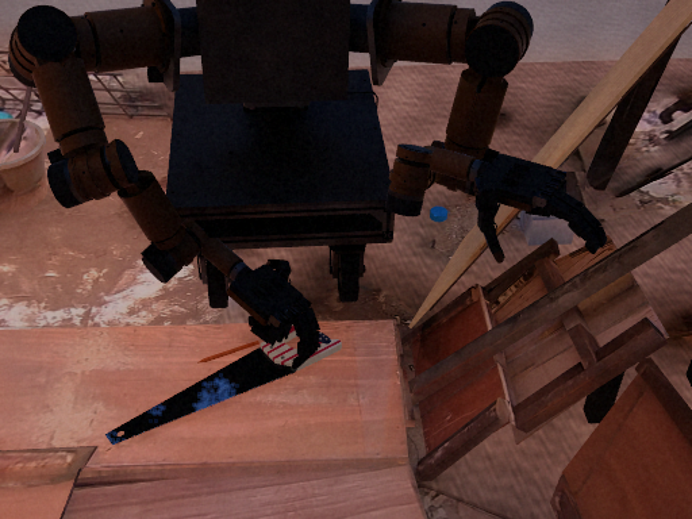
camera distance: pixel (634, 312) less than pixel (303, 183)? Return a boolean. True
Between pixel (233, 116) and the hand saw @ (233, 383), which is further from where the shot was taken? Pixel (233, 116).
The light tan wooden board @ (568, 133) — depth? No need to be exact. 206 cm.
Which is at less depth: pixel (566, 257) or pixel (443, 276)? Pixel (566, 257).
